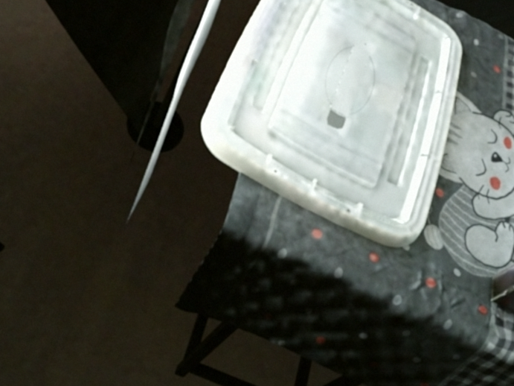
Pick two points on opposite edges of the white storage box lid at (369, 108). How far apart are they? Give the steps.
Actual size ≈ 27.7 cm
Opposite edges: (238, 42), (444, 146)
Apparent size = √((444 − 238)² + (146 − 42)²) = 231 px
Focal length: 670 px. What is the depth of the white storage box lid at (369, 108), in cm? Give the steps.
Distance = focal length × actual size / apparent size = 670 × 27.7 / 231 = 80.3 cm
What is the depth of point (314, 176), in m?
0.720
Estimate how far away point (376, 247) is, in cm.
71.2
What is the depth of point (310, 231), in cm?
69.4
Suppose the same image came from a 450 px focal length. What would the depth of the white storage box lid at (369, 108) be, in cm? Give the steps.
Distance = focal length × actual size / apparent size = 450 × 27.7 / 231 = 54.0 cm
